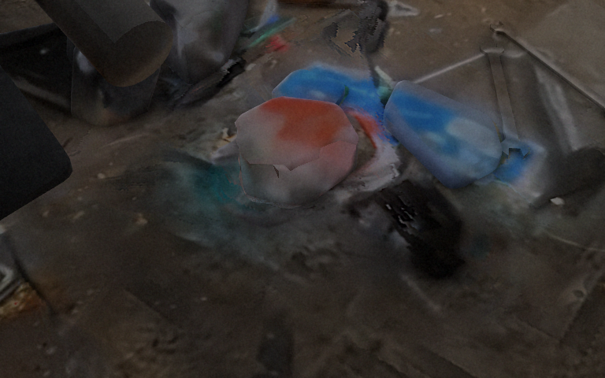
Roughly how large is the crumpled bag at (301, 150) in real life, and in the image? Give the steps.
True size ≈ 11.1 cm
Edges: (238, 156), (358, 146)
Size in the image = √((358 − 238)² + (156 − 146)²) = 120 px
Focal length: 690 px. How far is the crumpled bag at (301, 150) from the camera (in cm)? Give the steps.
Depth = focal length × true size / size in the image = 690 × 11.1 / 120 = 63.8 cm
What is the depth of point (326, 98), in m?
0.71
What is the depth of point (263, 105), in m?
0.64
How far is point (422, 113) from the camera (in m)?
0.68
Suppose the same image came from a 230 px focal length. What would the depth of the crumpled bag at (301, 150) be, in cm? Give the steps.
Depth = focal length × true size / size in the image = 230 × 11.1 / 120 = 21.3 cm
